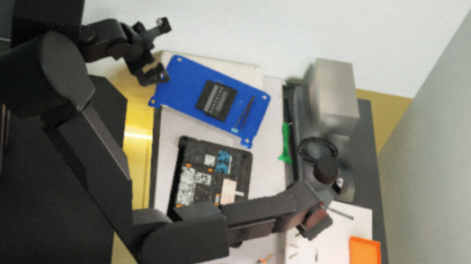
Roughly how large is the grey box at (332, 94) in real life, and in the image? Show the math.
Real size: about 19.1 cm
Edge pixels: (329, 59), (337, 134)
Apparent size = sqrt((337 - 329)^2 + (134 - 59)^2) = 75 px
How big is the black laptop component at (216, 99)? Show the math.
Real size: about 8.1 cm
Edge pixels: (200, 93), (231, 106)
Apparent size = sqrt((231 - 200)^2 + (106 - 93)^2) = 34 px
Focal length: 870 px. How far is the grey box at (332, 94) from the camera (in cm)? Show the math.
Depth = focal length * real size / apparent size = 870 * 19.1 / 75 = 221.6 cm
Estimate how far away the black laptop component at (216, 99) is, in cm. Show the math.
Depth = focal length * real size / apparent size = 870 * 8.1 / 34 = 207.3 cm
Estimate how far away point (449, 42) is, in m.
2.165
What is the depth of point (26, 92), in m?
1.395
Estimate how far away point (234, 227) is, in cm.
161.4
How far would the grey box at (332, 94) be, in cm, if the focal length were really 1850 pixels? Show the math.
Depth = focal length * real size / apparent size = 1850 * 19.1 / 75 = 471.1 cm
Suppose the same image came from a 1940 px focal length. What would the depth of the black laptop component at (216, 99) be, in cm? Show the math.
Depth = focal length * real size / apparent size = 1940 * 8.1 / 34 = 462.2 cm
